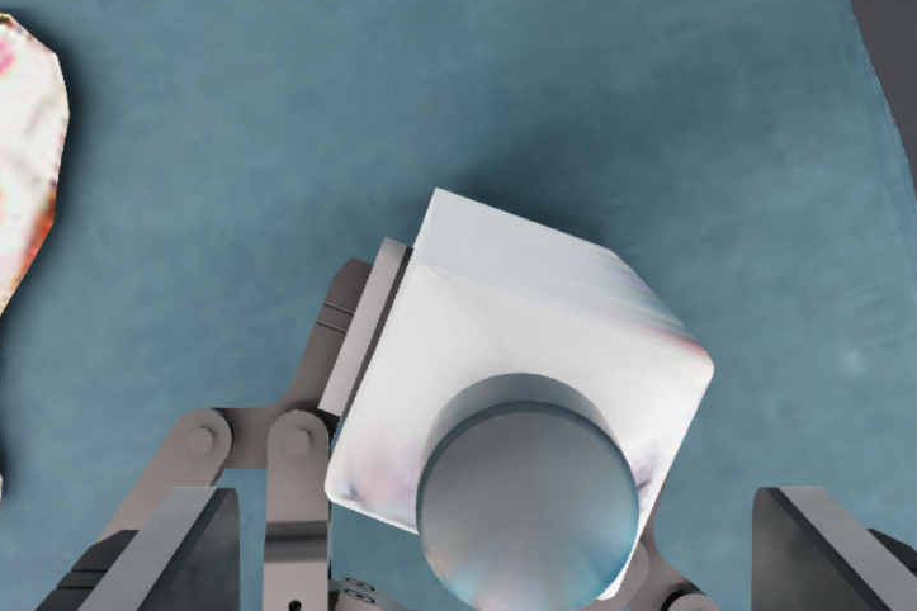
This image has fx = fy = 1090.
How far in front of the end effector tip, along its axis, is the spot at <434, 344> in mm? Tell me briefly. About 59 mm, forward only.
How far do I shift left or right to line up with the spot at <434, 344> in mm? Tell me briefly. Just about 8 mm left.
If I want the jaws centered on the spot at <434, 344> vertically in the wrist view, how far up or down do I go in mm? Tell me briefly. Roughly 14 mm up.
